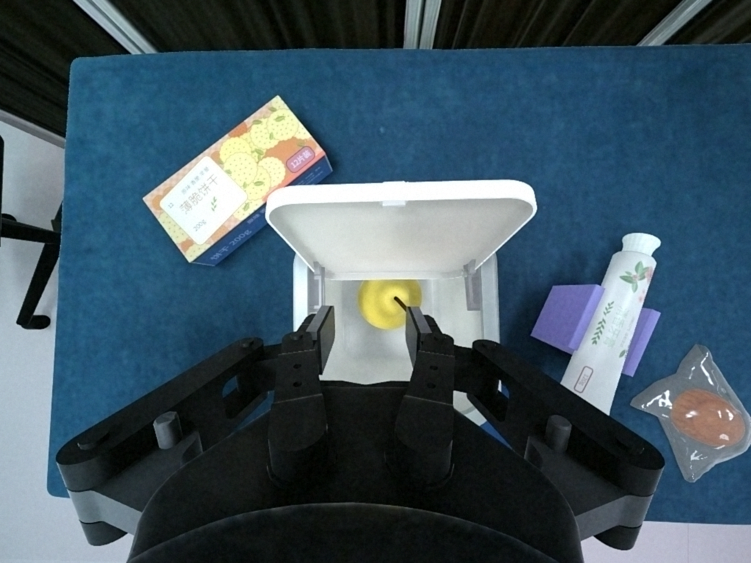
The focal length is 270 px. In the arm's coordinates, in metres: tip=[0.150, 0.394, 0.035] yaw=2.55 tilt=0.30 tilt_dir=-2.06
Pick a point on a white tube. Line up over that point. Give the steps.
White tube: pixel (617, 316)
Going straight down, the gripper lands at: (375, 309)
Gap right in the image: about 0.244 m
Gap up in the image: about -0.005 m
Image right, in the arm's axes = (cos(yaw), sin(yaw)) = (cos(2.55), sin(2.55)) = (-0.830, 0.558)
Image up, in the arm's axes = (-sin(yaw), cos(yaw)) = (-0.558, -0.830)
Move = gap right * image right + gap up * image up = 0.244 * (-0.830, 0.558) + (-0.005) * (-0.558, -0.830) = (-0.200, 0.140) m
New position = tip + move = (0.150, 0.394) + (-0.200, 0.140) = (-0.050, 0.534) m
Distance to move = sqrt((-0.200)^2 + 0.140^2) = 0.244 m
Lined up already (within 0.02 m)? 0.244 >= 0.02, so no
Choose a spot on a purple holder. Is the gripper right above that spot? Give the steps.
Purple holder: pixel (572, 301)
Going straight down, the gripper lands at: (375, 309)
Gap right in the image: about 0.219 m
Gap up in the image: about 0.009 m
Image right, in the arm's axes = (cos(yaw), sin(yaw)) = (cos(2.55), sin(2.55)) = (-0.830, 0.558)
Image up, in the arm's axes = (-sin(yaw), cos(yaw)) = (-0.558, -0.830)
Move = gap right * image right + gap up * image up = 0.219 * (-0.830, 0.558) + 0.009 * (-0.558, -0.830) = (-0.187, 0.115) m
New position = tip + move = (0.150, 0.394) + (-0.187, 0.115) = (-0.037, 0.509) m
Distance to move = sqrt((-0.187)^2 + 0.115^2) = 0.220 m
Lined up (within 0.02 m)? 0.220 >= 0.02, so no
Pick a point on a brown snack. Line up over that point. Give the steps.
Brown snack: pixel (695, 411)
Going straight down, the gripper lands at: (375, 309)
Gap right in the image: about 0.374 m
Gap up in the image: about -0.120 m
Image right, in the arm's axes = (cos(yaw), sin(yaw)) = (cos(2.55), sin(2.55)) = (-0.830, 0.558)
Image up, in the arm's axes = (-sin(yaw), cos(yaw)) = (-0.558, -0.830)
Move = gap right * image right + gap up * image up = 0.374 * (-0.830, 0.558) + (-0.120) * (-0.558, -0.830) = (-0.243, 0.308) m
New position = tip + move = (0.150, 0.394) + (-0.243, 0.308) = (-0.093, 0.702) m
Distance to move = sqrt((-0.243)^2 + 0.308^2) = 0.392 m
Lined up already (within 0.02 m)? 0.392 >= 0.02, so no
